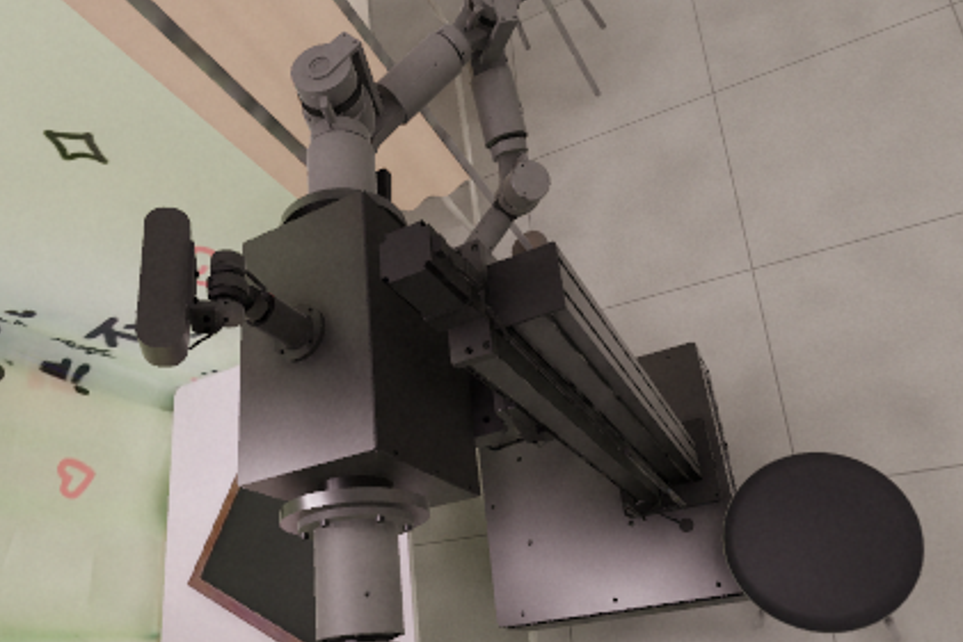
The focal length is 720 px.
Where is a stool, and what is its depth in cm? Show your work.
Position in the image: (856, 542)
Edge pixels: (814, 632), (832, 452)
Span in pixels = √((832 − 814)² + (632 − 452)²) = 181 px
True span ≈ 31.1 cm
Distance = focal length × true span / span in pixels = 720 × 31.1 / 181 = 123.7 cm
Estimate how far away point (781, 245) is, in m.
1.90
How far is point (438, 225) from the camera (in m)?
2.46
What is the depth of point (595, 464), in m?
1.15
